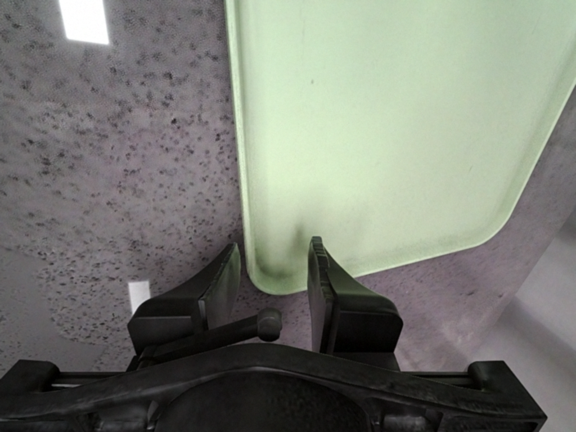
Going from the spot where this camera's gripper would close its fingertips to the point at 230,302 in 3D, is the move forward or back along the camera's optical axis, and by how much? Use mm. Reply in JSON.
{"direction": "back", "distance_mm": 22}

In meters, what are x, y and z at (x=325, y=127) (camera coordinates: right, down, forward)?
(0.024, -0.057, 0.180)

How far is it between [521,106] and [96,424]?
32.0cm

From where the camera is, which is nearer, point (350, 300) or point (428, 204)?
point (350, 300)

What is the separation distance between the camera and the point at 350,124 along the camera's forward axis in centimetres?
18.5

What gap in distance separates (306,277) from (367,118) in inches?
5.20

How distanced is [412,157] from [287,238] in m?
0.115

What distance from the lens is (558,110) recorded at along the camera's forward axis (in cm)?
22.6

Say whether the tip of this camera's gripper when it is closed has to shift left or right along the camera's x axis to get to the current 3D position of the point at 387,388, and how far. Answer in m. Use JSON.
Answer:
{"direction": "right", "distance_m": 0.034}

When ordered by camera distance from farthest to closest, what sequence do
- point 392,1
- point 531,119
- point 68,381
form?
point 531,119, point 392,1, point 68,381

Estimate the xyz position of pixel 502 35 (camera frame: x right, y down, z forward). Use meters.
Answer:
(0.144, -0.122, 0.189)

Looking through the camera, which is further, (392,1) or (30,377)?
(392,1)

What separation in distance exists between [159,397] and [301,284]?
166mm

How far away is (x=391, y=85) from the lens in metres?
0.181

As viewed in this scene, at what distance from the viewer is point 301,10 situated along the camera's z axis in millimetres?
144

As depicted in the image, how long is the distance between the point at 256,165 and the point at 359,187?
0.272 feet

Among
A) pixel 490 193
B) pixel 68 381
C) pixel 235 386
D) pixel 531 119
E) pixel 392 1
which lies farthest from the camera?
pixel 490 193

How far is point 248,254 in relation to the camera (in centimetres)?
19.3

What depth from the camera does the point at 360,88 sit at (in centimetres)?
17.4

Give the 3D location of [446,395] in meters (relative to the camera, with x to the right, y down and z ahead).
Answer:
(0.044, 0.049, 0.077)

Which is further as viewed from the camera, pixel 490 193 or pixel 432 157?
pixel 490 193

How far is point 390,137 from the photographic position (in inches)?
7.87

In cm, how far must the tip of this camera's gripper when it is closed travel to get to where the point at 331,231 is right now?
7.8

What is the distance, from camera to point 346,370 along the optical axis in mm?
73

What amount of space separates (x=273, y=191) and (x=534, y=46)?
21.6 centimetres

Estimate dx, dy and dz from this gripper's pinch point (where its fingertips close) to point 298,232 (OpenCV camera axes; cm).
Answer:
(1.7, -1.1, 5.4)

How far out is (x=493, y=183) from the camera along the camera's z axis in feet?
0.863
